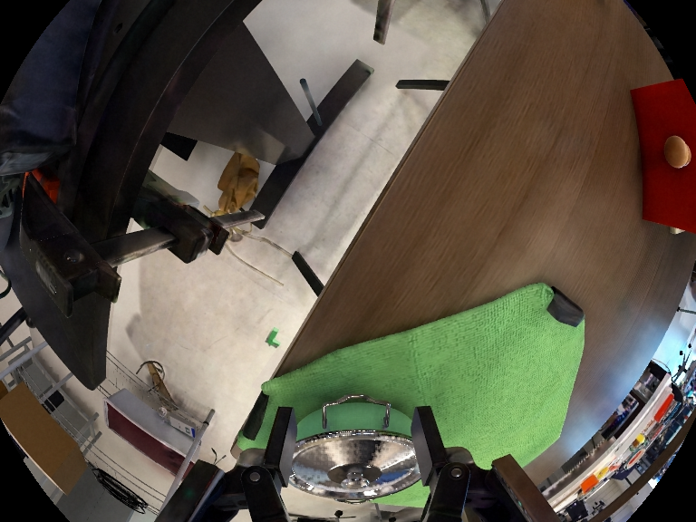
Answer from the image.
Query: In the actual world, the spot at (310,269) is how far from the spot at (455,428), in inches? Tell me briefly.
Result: The real-world distance between the spot at (310,269) and the spot at (455,428) is approximately 25.1in.
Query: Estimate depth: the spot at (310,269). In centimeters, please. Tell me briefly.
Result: In camera coordinates, the spot at (310,269) has a depth of 76.1cm.
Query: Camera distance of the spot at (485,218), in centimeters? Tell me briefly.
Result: Seen from the camera, the spot at (485,218) lies at a depth of 12.4cm.
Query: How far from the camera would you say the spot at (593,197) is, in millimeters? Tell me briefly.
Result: The spot at (593,197) sits 119mm from the camera.
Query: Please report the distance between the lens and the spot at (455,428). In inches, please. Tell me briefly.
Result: The distance between the lens and the spot at (455,428) is 6.4in.
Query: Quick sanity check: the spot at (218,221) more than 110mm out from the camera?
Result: Yes
